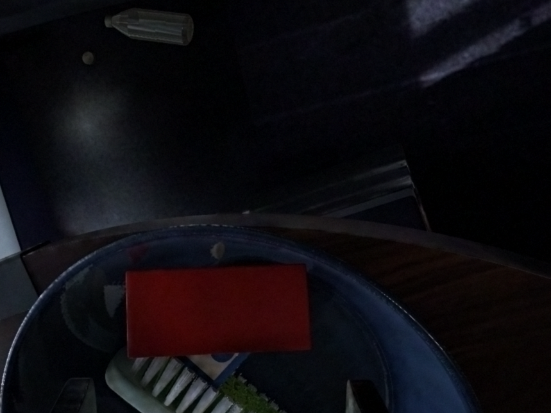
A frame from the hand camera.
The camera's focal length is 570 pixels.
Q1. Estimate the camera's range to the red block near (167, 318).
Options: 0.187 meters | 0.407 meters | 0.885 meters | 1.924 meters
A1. 0.187 meters

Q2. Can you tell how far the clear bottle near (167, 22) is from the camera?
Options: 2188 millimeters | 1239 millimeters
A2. 1239 millimeters

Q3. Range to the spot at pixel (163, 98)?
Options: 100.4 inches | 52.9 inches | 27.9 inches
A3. 52.9 inches

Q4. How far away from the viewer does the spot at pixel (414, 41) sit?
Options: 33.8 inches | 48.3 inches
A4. 48.3 inches

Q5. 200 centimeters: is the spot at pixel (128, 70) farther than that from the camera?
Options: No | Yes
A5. No

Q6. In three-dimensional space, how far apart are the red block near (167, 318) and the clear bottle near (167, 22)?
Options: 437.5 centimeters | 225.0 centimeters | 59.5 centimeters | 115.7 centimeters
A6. 115.7 centimeters

